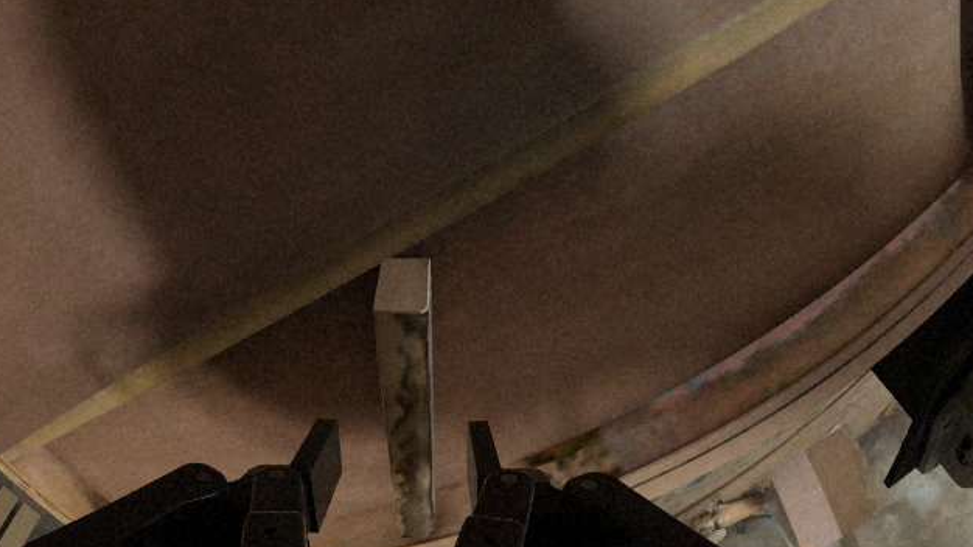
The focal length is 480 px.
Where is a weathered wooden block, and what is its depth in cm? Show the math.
Location: (415, 372)
Endpoints: (382, 398), (433, 397)
Size in pixels = sqrt((433 - 382)^2 + (398 - 397)^2) = 51 px
Real size: about 1.9 cm
Distance = focal length * real size / size in pixels = 480 * 1.9 / 51 = 17.9 cm
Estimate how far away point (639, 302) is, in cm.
19.4
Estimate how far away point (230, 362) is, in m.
0.21
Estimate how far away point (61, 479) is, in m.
0.27
